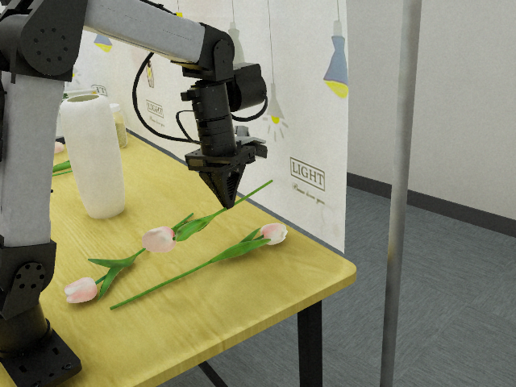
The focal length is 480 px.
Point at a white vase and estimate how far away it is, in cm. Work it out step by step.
Location: (93, 181)
Endpoints: (82, 95), (107, 218)
Size in the image = √((107 − 82)² + (218 − 95)²) = 126 px
Real size ≈ 24.7 cm
Distance from the camera = focal length × real size ÷ size in the image = 480 × 24.7 ÷ 126 = 94.1 cm
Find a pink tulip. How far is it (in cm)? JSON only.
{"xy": [84, 289], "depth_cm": 69.9}
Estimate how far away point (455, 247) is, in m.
2.126
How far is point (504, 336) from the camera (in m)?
1.613
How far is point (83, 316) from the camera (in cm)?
68.3
